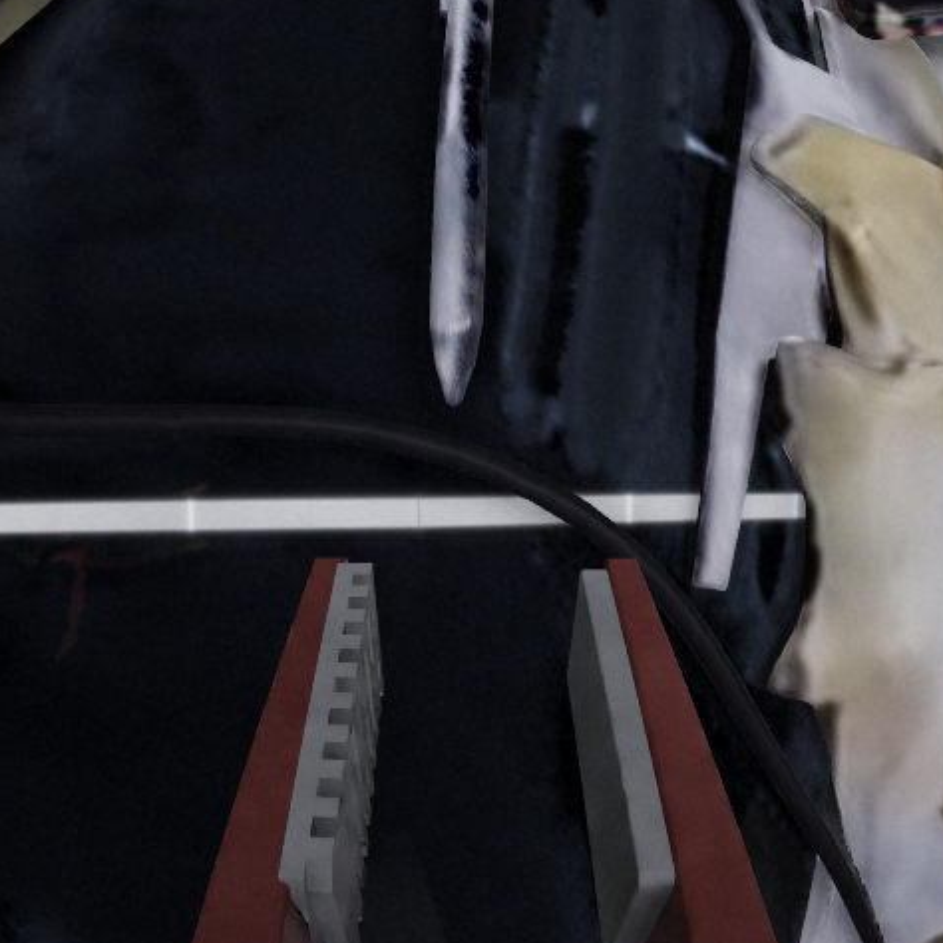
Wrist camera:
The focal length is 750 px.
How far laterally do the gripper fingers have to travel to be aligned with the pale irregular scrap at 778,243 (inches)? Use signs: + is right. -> 2.9
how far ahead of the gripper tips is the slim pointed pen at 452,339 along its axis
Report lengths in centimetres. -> 6.4
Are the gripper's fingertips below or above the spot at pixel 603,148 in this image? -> below
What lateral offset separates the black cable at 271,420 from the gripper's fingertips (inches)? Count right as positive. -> -1.4
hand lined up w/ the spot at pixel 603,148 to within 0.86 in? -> no
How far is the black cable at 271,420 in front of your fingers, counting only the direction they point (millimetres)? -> 51
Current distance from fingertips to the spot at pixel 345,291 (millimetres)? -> 82
